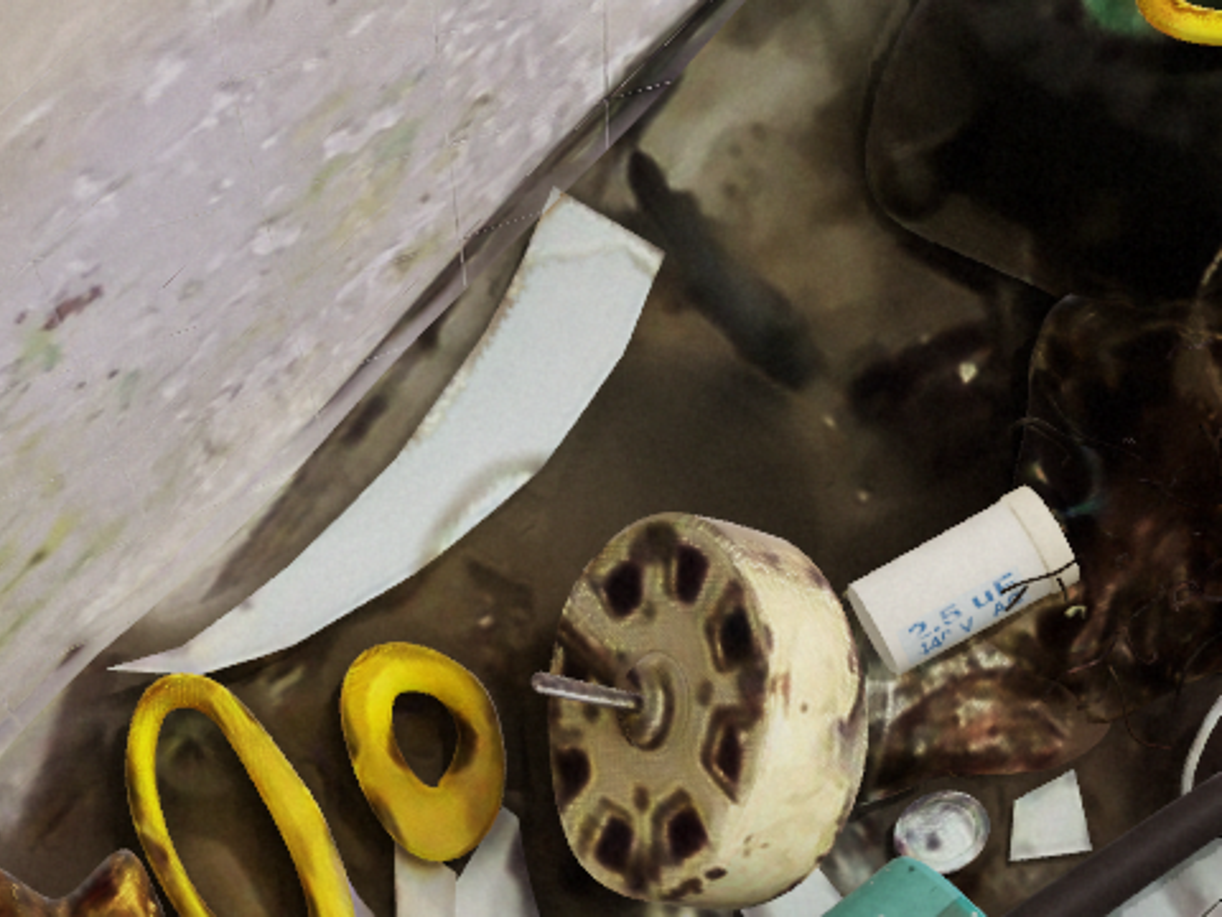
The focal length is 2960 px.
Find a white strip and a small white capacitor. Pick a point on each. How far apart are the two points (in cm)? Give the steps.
White strip: at (543, 329), depth: about 82.8 cm
Small white capacitor: at (933, 576), depth: about 77.6 cm
Gap in the image plane: about 12.0 cm
Depth gap = 82.8 - 77.6 = 5.2 cm
Straight-line distance = sqrt(gap in the image plane^2 + depth gap^2) = sqrt(12.0^2 + 5.2^2) = 13.1 cm
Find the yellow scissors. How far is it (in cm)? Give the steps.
Position in the image: (378, 767)
Edges: (395, 642), (460, 858)
Size in the image = sqrt((460 - 395)^2 + (858 - 642)^2) = 226 px
Actual size: about 6.0 cm
Depth = focal length * actual size / size in the image = 2960 * 6.0 / 226 = 78.6 cm
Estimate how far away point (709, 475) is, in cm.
82.2
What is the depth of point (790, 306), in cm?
83.7
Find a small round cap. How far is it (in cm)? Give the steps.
Position in the image: (940, 829)
Edges: (901, 813), (982, 845)
Size in the image = sqrt((982 - 901)^2 + (845 - 813)^2) = 87 px
Actual size: about 2.2 cm
Depth = focal length * actual size / size in the image = 2960 * 2.2 / 87 = 74.9 cm
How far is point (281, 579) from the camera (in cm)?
81.2
